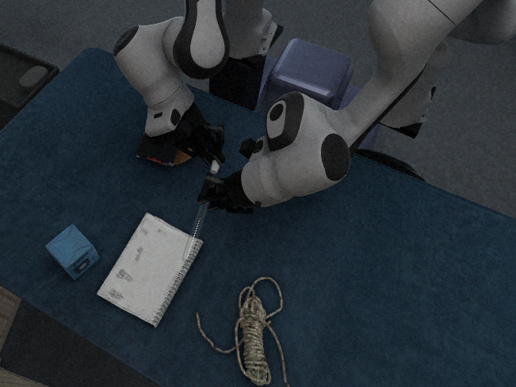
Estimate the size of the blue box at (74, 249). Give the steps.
Actual span: about 8.0 cm
Endpoints: (58, 264), (87, 238)
Span in pixels = sqrt((87 - 58)^2 + (264 - 238)^2) = 39 px
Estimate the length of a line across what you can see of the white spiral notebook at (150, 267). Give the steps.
Actual span: about 20.9 cm
Endpoints: (126, 311), (174, 226)
Span in pixels = sqrt((174 - 126)^2 + (311 - 226)^2) = 98 px
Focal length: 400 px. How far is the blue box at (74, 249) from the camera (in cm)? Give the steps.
Distance from the camera = focal length * actual span / span in pixels = 400 * 8.0 / 39 = 82.1 cm
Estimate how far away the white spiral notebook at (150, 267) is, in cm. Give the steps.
Distance from the camera = focal length * actual span / span in pixels = 400 * 20.9 / 98 = 85.3 cm
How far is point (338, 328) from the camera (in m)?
0.83
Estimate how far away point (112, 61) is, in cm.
124.9
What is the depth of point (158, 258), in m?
0.90
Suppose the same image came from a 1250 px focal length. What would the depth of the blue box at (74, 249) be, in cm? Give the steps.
Distance from the camera = focal length * actual span / span in pixels = 1250 * 8.0 / 39 = 256.4 cm
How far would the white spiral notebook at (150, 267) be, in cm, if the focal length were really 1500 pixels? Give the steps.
Distance from the camera = focal length * actual span / span in pixels = 1500 * 20.9 / 98 = 319.9 cm
